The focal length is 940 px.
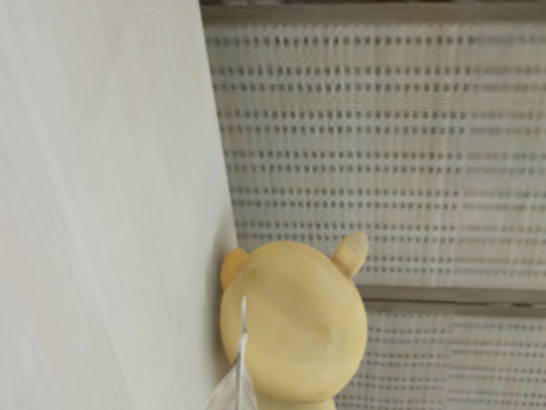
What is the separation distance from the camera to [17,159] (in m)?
0.330

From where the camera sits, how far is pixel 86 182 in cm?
40.5

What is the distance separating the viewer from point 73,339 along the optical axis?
0.389 metres

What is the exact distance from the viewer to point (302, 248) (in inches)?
28.09

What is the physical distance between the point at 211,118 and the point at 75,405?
1.061ft

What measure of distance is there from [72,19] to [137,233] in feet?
0.445

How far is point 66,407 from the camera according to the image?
1.251 feet

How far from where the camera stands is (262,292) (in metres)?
0.679

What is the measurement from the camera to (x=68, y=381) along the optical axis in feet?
1.260

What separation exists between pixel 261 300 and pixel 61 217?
12.51 inches

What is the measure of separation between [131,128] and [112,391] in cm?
13.1

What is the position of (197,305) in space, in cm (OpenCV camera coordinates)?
(-5.2, 6.9, 64.0)

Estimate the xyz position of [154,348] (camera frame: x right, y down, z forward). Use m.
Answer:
(-0.067, 0.081, 0.525)

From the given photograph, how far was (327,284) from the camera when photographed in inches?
27.00

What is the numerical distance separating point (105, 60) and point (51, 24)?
0.222 ft

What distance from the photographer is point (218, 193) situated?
71.1cm

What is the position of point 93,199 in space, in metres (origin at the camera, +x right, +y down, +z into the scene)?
(-0.079, -0.002, 0.415)
